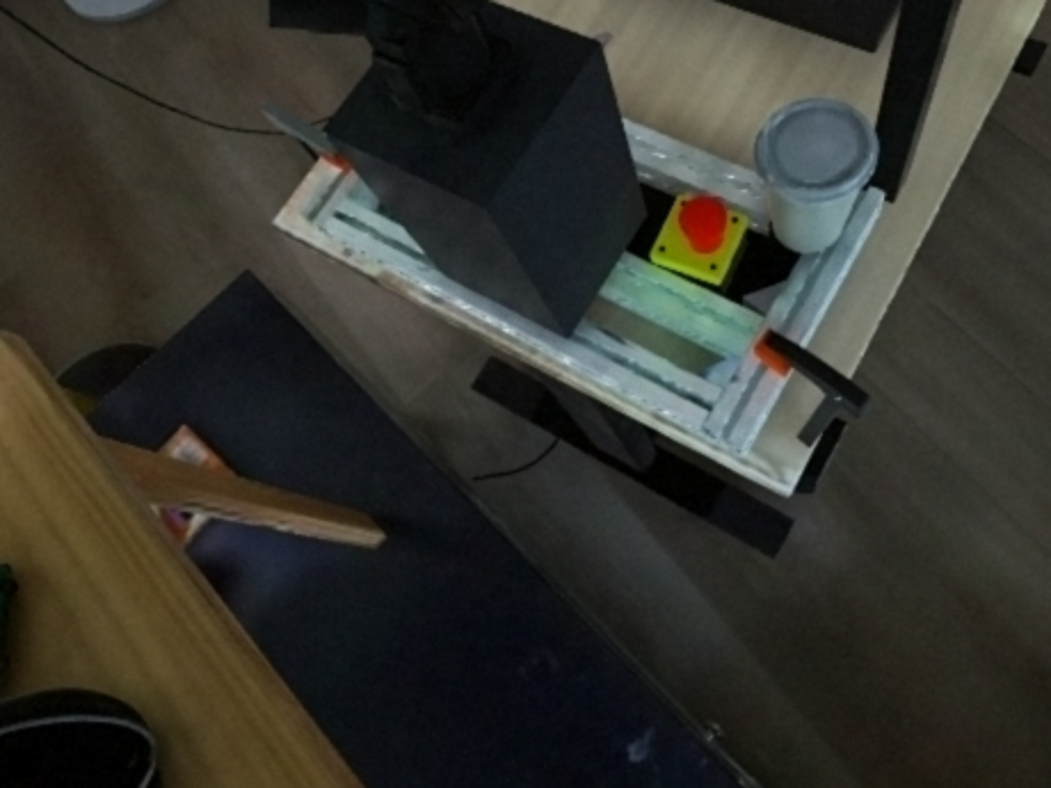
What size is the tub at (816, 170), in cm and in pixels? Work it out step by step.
Actual span: about 11.5 cm
Edge pixels: (774, 229), (842, 102)
Span in the image = sqrt((842 - 774)^2 + (229 - 102)^2) = 144 px
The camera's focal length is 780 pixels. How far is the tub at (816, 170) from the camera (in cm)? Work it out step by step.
Depth = focal length * actual span / span in the image = 780 * 11.5 / 144 = 62.3 cm
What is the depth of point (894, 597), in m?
1.25
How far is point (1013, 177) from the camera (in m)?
1.46
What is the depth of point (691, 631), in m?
1.28
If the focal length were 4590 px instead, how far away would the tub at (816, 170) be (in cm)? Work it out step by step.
Depth = focal length * actual span / span in the image = 4590 * 11.5 / 144 = 366.6 cm
